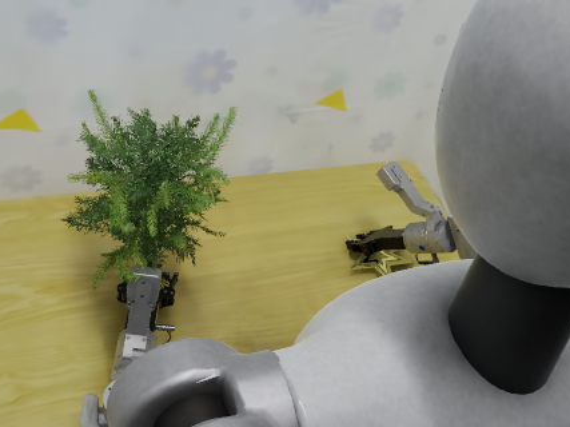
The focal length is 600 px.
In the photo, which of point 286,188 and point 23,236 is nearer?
point 23,236

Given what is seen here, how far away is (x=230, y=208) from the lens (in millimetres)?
1201

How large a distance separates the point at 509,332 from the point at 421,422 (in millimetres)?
82

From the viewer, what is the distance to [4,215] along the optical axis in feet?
3.555

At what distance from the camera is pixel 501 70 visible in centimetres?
29.0

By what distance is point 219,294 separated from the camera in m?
1.062

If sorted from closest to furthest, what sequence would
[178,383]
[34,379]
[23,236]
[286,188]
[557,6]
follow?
[557,6], [178,383], [34,379], [23,236], [286,188]

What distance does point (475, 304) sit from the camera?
1.315 ft

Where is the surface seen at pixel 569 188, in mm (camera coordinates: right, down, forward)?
(131, -11, 275)

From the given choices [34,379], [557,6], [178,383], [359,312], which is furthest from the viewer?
[34,379]

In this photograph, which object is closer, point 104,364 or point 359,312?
point 359,312

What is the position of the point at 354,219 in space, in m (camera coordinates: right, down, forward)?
(0.145, 0.013, 1.249)

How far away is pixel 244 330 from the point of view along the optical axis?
1023mm

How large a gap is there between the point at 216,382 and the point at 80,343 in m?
0.628

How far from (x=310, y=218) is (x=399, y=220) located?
19.8 cm

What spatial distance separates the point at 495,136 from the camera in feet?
0.980

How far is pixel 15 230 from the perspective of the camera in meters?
1.067

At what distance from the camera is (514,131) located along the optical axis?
0.287 metres

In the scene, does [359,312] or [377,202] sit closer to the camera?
[359,312]

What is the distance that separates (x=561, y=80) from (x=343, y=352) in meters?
0.228

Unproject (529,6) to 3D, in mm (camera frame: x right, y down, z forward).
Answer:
(114, -97, 279)

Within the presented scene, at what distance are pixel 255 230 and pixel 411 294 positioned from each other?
2.430 ft

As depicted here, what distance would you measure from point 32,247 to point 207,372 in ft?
2.516
